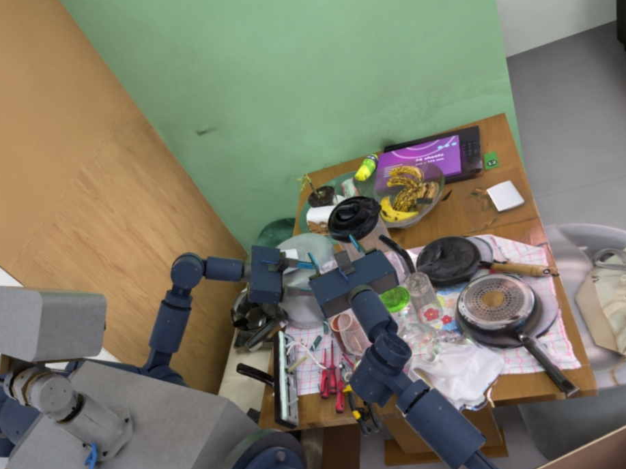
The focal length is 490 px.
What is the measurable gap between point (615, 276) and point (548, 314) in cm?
23.4

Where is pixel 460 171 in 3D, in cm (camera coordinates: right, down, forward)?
(47.2, -20.1, 156.7)

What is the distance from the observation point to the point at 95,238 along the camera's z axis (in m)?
1.50

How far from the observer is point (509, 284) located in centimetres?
115.0

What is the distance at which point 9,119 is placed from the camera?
132.8 centimetres

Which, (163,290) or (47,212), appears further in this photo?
(163,290)

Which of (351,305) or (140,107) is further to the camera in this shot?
(140,107)

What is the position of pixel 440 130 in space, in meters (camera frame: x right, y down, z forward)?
(0.471, -0.383, 1.813)

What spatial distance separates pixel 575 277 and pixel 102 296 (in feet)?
3.83

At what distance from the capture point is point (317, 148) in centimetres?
191.6

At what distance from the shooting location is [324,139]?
74.17 inches

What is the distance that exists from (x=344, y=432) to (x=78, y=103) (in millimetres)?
1427

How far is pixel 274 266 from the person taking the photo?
120.6cm

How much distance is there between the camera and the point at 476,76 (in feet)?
5.46

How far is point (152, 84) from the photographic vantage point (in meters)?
1.79

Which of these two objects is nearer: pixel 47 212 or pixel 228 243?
pixel 47 212

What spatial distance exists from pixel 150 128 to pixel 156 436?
1.54 m
